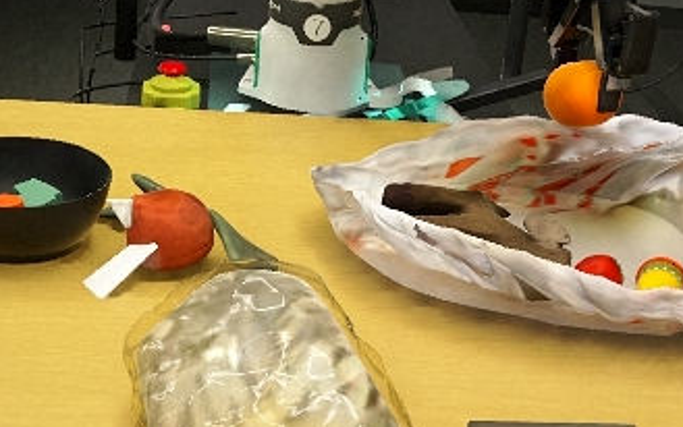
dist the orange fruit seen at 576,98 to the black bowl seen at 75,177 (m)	0.5
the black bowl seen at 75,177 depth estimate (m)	1.3
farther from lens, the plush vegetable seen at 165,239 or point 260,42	point 260,42
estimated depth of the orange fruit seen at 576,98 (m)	1.2
